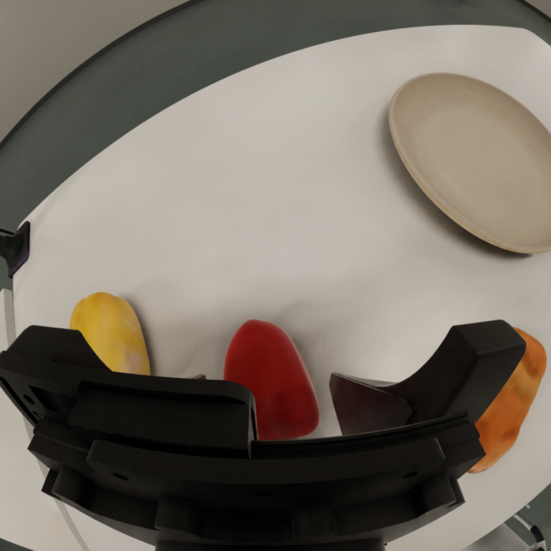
Of the surface at (x=292, y=233) and the surface at (x=480, y=429), the lower depth value goes to the surface at (x=480, y=429).
The vector from the beige round plate at pixel (x=470, y=156) to the surface at (x=480, y=429) has a length of 9.4 inches.
Of the surface at (x=546, y=426) and the surface at (x=503, y=128), the shallower in depth is the surface at (x=546, y=426).
